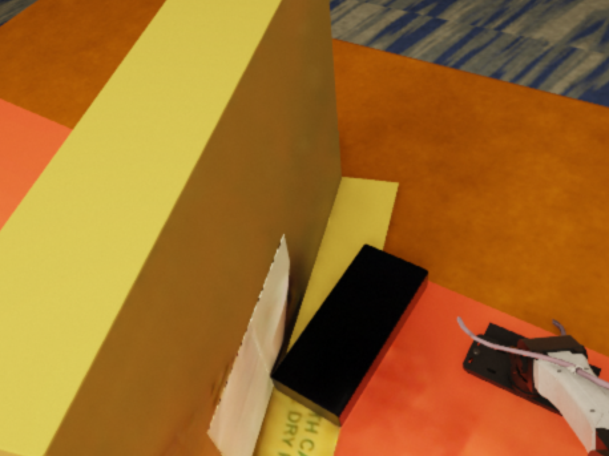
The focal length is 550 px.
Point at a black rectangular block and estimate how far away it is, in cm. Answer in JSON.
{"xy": [361, 335], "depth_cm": 88.8}
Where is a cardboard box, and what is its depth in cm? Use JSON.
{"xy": [142, 266], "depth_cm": 43.7}
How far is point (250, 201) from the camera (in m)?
0.650
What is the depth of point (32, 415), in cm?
37.3
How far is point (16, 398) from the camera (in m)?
0.382
